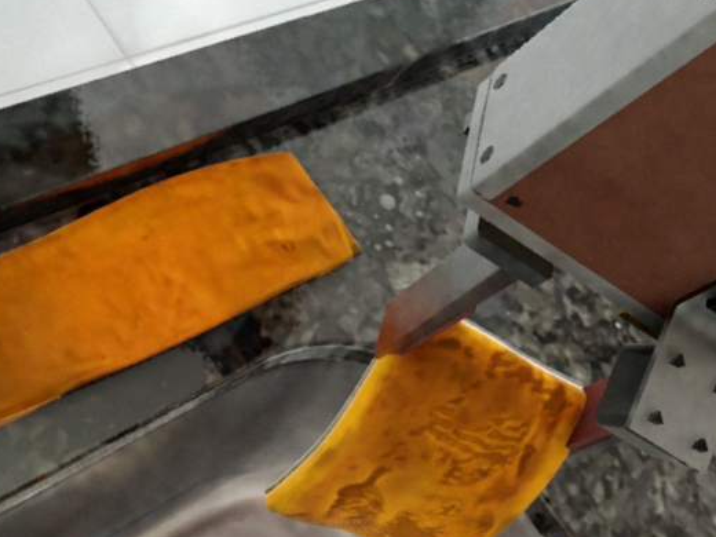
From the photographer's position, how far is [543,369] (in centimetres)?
37.4

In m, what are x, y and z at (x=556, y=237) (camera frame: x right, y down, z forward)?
(0.049, -0.008, 0.274)

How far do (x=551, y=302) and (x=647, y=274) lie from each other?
1.061 ft

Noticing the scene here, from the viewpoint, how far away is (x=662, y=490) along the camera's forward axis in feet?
1.86

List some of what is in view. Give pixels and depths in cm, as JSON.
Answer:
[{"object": "orange yellow sponge", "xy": [391, 471], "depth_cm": 36.1}, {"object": "orange cloth strip", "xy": [19, 324], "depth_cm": 45.9}]

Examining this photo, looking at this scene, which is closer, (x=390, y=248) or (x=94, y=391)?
(x=94, y=391)

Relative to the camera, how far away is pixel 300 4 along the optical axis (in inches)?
78.02

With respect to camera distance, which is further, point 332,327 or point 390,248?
point 390,248

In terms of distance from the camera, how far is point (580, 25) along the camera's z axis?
10.30 inches

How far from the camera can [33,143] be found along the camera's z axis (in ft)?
1.59

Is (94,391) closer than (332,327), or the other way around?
(94,391)

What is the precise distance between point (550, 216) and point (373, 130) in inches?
13.61

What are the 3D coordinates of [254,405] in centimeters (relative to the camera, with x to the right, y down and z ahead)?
(-5.3, 7.0, 56.0)

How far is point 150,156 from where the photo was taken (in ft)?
1.67

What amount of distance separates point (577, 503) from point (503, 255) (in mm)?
288

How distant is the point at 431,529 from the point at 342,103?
11.49 inches

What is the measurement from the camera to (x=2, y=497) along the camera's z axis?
0.43 m

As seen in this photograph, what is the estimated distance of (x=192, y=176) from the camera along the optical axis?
0.53 metres
